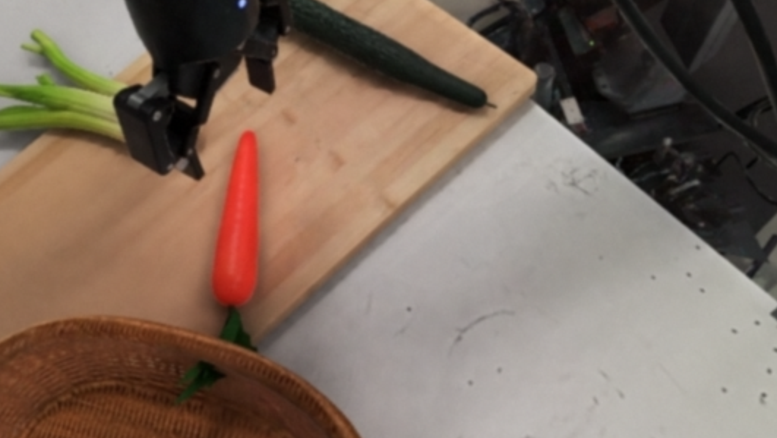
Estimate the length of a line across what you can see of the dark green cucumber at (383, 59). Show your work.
Actual span ≈ 3.6 cm
Edges: (377, 73), (394, 39)
Span in the image = √((394 - 377)² + (73 - 39)²) = 38 px
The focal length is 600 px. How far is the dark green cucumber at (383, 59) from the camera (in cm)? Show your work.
Depth = focal length × actual span / span in the image = 600 × 3.6 / 38 = 56.8 cm
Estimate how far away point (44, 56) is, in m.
0.765
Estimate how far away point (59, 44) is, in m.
0.768
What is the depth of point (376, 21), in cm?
64.6
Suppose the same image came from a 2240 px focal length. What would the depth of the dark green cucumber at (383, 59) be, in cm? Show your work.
Depth = focal length × actual span / span in the image = 2240 × 3.6 / 38 = 212.2 cm
